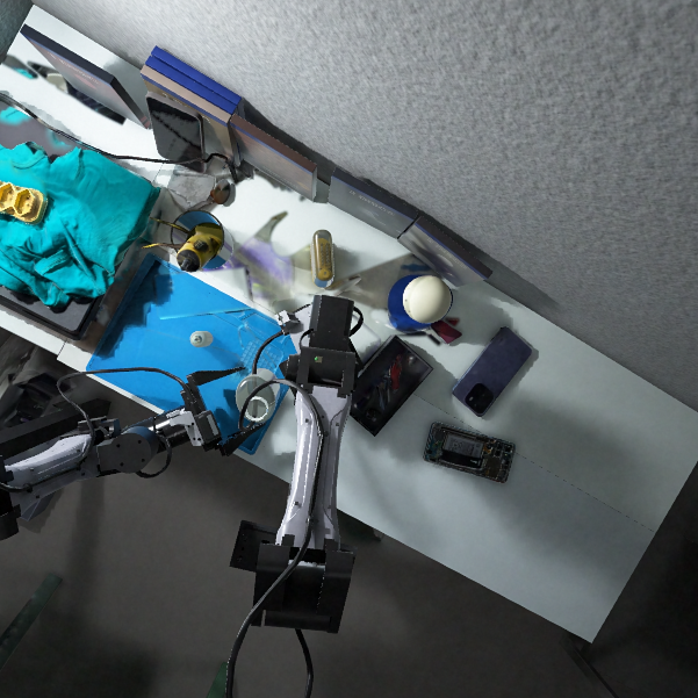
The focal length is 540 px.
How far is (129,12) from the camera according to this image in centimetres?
68.8

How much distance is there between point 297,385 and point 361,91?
31.6cm

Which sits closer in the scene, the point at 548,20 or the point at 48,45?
the point at 548,20

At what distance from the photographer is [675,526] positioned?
1.676 metres

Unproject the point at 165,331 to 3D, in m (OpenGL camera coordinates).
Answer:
(-0.314, 0.030, -0.921)

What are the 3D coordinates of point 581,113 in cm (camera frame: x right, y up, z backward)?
(16.7, 16.9, -38.5)

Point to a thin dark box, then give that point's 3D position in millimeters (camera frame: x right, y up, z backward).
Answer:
(379, 203), at (44, 211, -782)

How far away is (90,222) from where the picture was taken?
0.801 meters

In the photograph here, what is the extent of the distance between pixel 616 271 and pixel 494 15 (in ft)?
1.188

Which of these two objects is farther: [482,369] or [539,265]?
[482,369]

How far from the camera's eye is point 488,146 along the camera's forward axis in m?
0.504

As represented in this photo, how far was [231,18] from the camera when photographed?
0.546 m

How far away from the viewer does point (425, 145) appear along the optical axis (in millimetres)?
577

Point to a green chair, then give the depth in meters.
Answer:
[35, 607], 1.513 meters

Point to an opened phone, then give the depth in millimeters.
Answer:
[493, 459], 966 millimeters

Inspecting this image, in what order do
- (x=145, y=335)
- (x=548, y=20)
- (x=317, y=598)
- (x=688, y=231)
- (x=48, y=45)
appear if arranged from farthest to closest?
(x=145, y=335) > (x=48, y=45) > (x=317, y=598) > (x=688, y=231) > (x=548, y=20)

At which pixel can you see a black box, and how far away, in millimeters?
[368,393], 938 millimeters

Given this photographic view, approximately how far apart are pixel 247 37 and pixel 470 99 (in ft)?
0.887

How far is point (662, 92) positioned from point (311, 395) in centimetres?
42.2

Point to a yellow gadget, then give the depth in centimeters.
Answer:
(33, 210), 76.5 centimeters

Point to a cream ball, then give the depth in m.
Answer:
(430, 294), 0.864 m

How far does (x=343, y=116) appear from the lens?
625 mm

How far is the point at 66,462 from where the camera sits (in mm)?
718
